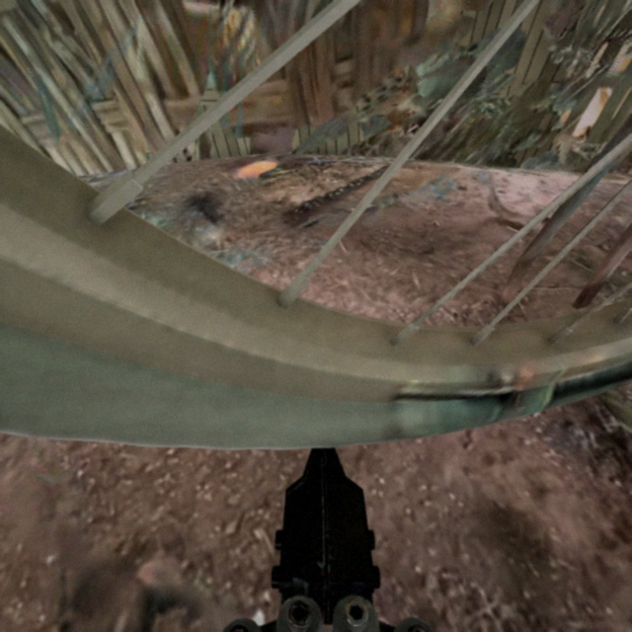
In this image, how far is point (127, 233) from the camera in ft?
0.211

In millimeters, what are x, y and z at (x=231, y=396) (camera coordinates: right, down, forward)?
(-19, 19, 84)

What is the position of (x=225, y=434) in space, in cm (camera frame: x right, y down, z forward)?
(-2.2, 2.9, 8.8)

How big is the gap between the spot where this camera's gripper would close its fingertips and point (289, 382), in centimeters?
6.3

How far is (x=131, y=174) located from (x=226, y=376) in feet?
0.146

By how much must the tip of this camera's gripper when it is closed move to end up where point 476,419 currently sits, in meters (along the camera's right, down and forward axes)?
(0.065, -0.002, 0.005)

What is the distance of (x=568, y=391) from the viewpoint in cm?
17.7

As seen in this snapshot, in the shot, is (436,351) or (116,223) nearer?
(116,223)

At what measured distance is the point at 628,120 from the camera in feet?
0.694

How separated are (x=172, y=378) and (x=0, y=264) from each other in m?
0.035

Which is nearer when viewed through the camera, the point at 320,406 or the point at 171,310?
the point at 171,310

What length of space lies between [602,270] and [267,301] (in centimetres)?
25.8

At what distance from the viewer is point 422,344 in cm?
13.3

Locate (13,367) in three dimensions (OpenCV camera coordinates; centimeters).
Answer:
(-4.5, 0.8, 5.4)

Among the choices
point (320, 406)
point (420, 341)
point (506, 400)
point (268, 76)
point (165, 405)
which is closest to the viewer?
point (268, 76)

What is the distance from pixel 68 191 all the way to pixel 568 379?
8.04 inches

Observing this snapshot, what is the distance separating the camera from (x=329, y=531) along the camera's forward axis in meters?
0.100

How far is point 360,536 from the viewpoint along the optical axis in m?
0.098

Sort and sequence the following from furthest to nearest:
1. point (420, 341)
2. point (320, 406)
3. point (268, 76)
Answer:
point (420, 341)
point (320, 406)
point (268, 76)

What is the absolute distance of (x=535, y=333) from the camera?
172mm

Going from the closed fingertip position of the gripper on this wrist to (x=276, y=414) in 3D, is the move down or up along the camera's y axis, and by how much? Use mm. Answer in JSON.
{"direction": "up", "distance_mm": 19}

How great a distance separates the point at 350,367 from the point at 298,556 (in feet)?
0.164

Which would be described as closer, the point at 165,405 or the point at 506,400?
the point at 165,405

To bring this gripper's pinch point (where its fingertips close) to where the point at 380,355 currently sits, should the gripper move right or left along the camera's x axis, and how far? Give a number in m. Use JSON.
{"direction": "right", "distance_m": 0.018}

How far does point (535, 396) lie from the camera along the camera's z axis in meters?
0.168

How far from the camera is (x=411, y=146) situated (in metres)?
0.074

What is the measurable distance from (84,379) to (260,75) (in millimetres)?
55
